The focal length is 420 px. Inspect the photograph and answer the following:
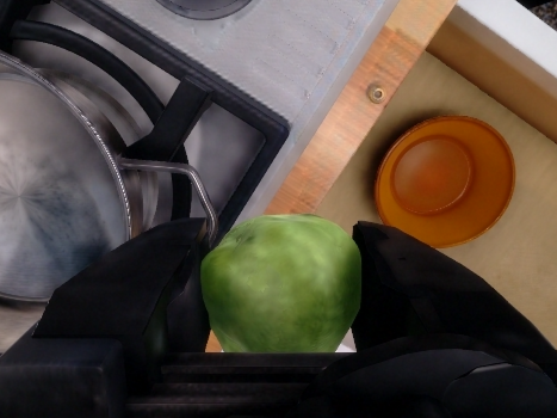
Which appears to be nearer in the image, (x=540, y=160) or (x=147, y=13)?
(x=147, y=13)

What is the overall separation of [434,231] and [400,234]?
7.67 inches

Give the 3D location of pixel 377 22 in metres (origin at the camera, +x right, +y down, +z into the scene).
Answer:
(0.035, -0.067, 0.150)

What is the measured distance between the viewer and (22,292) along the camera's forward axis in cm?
15.5

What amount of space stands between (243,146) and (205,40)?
0.040 meters

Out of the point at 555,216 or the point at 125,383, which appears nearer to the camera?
the point at 125,383

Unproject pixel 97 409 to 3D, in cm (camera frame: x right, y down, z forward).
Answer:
(-1.9, 2.1, 4.5)

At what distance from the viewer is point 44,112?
138mm

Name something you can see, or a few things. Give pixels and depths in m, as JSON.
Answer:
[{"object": "orange round container", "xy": [429, 174], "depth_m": 0.264}, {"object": "green vegetable", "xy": [314, 275], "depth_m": 0.071}]

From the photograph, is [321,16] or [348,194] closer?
[321,16]

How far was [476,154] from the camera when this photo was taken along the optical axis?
25.6 cm

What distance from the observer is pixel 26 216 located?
0.484ft

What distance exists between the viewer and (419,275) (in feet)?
0.204

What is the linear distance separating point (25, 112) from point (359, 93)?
0.119m

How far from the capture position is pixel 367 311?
7.1 cm

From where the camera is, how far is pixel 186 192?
0.151m

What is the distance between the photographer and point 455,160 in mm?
262

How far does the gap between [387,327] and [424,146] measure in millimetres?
219
